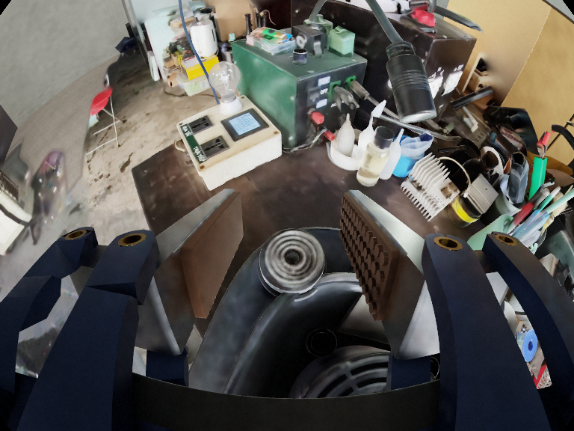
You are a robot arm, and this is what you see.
I'd like to know which is nearer the camera: the black gooseneck work light at (x=404, y=81) or the cream socket power meter box at (x=222, y=147).
A. the black gooseneck work light B. the cream socket power meter box
A. the black gooseneck work light
how far between the cream socket power meter box at (x=222, y=147) and the small dark grey box at (x=317, y=41)
A. 109 mm B. 247 mm C. 164 mm
B. 247 mm
Report the depth value at the point at (x=258, y=35).
A. 164 mm B. 359 mm
B. 359 mm
Distance of the small dark grey box at (x=317, y=41) from the lens?
A. 327 mm B. 715 mm C. 1563 mm
A. 327 mm
Depth to the point at (x=411, y=370), please.
A. 85 mm B. 18 mm C. 40 mm
C. 40 mm
Next, the distance between the point at (x=400, y=64) and the black gooseneck work light at (x=404, y=81). I need it in millimetres.
16 mm
Which is the far one, the pale yellow liquid bottle at (x=379, y=141) or the point at (x=264, y=363)?
A. the pale yellow liquid bottle at (x=379, y=141) B. the point at (x=264, y=363)
A. the pale yellow liquid bottle at (x=379, y=141)
